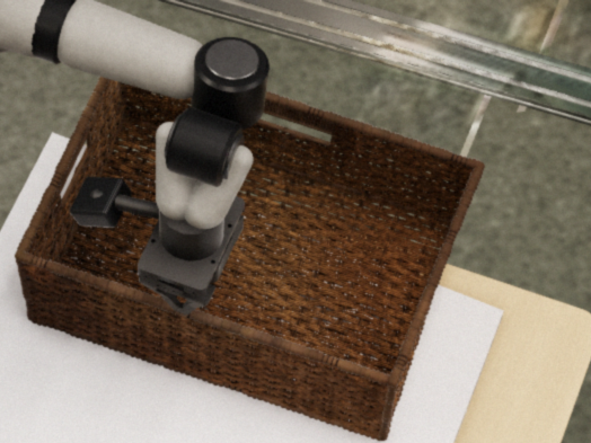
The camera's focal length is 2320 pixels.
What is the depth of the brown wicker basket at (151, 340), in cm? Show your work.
Actual size ≈ 29.1 cm
Opposite edges: (192, 377), (288, 97)
Size in pixels = √((288 - 192)² + (377 - 97)²) = 296 px
Distance from the camera = focal length · actual size / size in pixels = 2320 · 29.1 / 296 = 228.1 cm
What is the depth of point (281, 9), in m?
3.25
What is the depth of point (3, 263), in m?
2.33
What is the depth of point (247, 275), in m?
2.32
